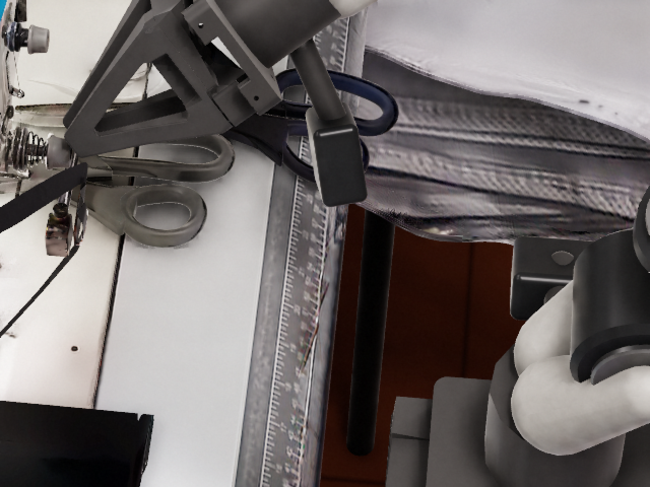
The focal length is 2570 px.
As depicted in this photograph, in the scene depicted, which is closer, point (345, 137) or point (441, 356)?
point (345, 137)

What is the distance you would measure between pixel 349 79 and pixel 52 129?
0.560 feet

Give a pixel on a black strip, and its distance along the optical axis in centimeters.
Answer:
(27, 203), 123.6 centimeters

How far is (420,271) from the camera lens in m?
2.334

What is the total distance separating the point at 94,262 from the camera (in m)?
1.390

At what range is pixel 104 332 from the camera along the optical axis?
1364mm

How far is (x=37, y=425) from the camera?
4.332ft

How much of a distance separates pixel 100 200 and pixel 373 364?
0.729m

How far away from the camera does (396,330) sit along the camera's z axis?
7.527ft

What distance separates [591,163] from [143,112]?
0.512 meters

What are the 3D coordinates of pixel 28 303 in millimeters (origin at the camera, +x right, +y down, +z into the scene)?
(-153, 31, 1327)

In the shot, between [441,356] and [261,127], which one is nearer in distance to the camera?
[261,127]

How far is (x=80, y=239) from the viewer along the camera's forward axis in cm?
127.0

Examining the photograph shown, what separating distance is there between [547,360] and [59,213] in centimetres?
34.4

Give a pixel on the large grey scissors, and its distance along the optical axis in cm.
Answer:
(109, 202), 139.9 cm

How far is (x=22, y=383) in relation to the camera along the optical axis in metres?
1.343

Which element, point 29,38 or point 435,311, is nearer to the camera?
point 29,38

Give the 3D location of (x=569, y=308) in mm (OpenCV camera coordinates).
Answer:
(96, 26, 1005)

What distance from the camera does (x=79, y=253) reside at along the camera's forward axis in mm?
1394

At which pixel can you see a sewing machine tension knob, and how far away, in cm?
(60,153), 127.2 cm
